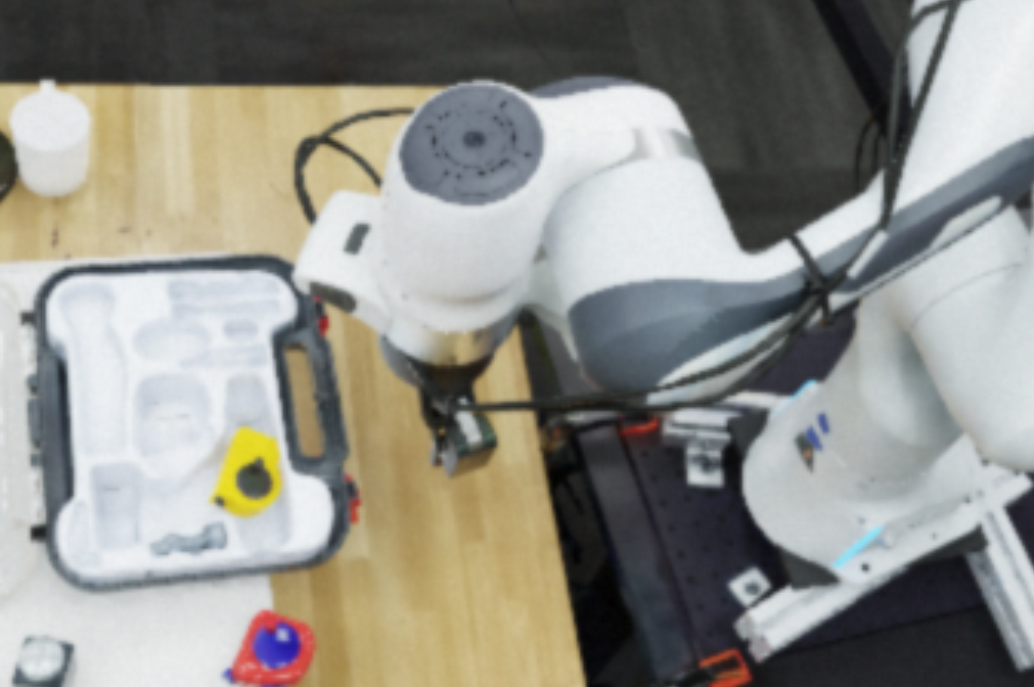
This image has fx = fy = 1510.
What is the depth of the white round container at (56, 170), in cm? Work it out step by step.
Actual size ≈ 11.3 cm
Opposite edges: (49, 80), (49, 196)
Apparent size = 196 - 80 = 116 px
Depth = focal length * actual size / apparent size = 1510 * 11.3 / 116 = 147.1 cm
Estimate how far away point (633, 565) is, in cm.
136.6
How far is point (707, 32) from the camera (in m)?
2.83
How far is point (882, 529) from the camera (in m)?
1.30
